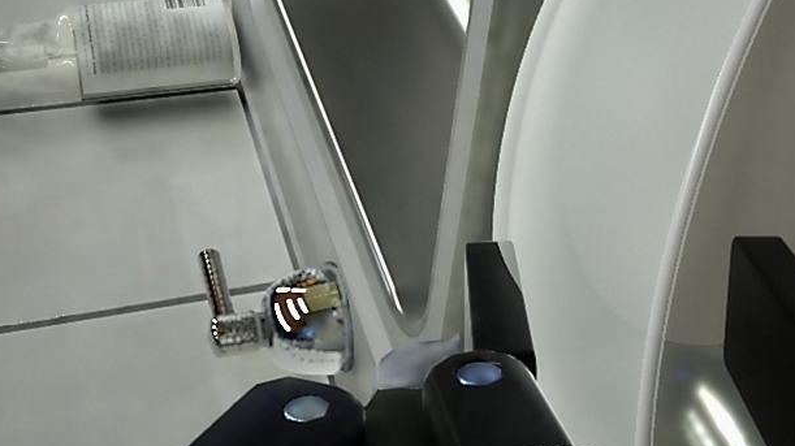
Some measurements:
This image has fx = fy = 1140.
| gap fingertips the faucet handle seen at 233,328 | 41 cm |
